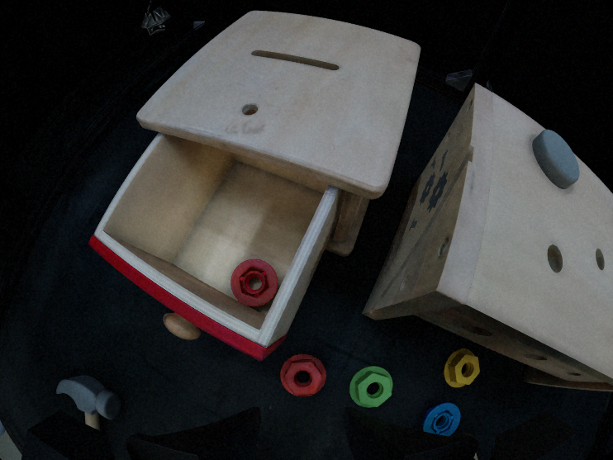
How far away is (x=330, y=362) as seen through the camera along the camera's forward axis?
17.9 cm

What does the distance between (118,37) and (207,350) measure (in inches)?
22.61

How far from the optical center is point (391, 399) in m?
0.167

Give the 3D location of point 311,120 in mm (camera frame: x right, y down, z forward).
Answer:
(3, -52, 118)

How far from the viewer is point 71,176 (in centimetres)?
24.2

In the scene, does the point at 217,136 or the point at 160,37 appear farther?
the point at 160,37

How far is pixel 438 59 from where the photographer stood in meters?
0.258

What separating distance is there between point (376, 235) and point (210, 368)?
0.571 ft

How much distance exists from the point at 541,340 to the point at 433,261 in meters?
0.058

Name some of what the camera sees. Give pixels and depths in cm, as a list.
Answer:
- red nut [297,363]: 16.6 cm
- wooden toy [458,235]: 7.9 cm
- yellow nut [454,379]: 16.1 cm
- hammer [96,395]: 13.8 cm
- green nut [360,379]: 16.8 cm
- wooden box [273,111]: 12.0 cm

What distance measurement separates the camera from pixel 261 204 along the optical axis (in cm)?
21.2

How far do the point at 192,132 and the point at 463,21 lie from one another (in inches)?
12.43

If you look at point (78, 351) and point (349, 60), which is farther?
point (78, 351)

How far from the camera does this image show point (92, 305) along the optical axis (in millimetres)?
187

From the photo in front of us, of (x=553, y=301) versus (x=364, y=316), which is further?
(x=364, y=316)

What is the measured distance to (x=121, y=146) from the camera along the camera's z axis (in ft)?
0.827

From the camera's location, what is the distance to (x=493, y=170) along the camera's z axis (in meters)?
0.090

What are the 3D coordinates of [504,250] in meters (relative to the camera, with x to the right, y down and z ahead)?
(0.074, 0.008, 0.078)
